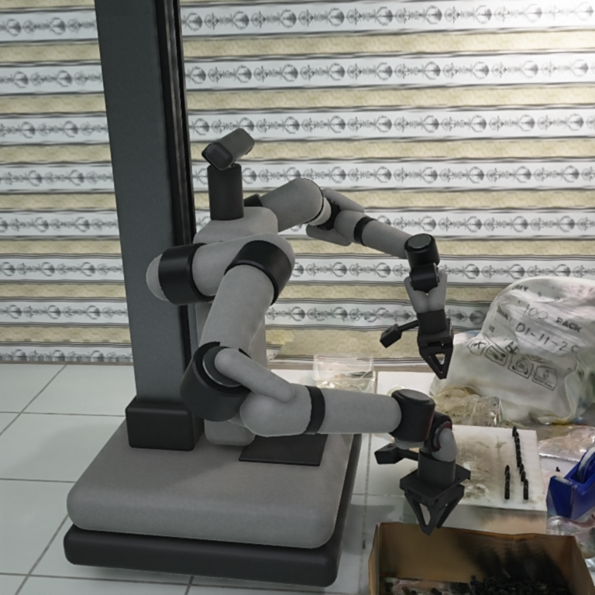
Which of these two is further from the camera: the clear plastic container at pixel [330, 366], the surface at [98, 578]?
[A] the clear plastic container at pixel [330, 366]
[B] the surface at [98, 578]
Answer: [A] the clear plastic container at pixel [330, 366]
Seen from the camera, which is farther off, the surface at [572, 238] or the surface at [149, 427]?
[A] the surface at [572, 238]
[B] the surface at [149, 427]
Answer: [A] the surface at [572, 238]
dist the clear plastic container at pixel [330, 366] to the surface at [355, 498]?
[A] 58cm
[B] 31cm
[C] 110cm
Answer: [A] 58cm
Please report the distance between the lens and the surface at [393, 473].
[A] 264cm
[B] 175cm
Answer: [B] 175cm
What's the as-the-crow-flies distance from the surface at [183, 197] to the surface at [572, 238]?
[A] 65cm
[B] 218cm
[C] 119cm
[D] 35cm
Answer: [C] 119cm
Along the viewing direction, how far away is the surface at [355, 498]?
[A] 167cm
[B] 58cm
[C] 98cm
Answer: [A] 167cm
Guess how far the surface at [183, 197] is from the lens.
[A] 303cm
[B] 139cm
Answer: [B] 139cm
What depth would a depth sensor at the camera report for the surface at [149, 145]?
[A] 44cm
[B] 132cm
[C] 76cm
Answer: [B] 132cm
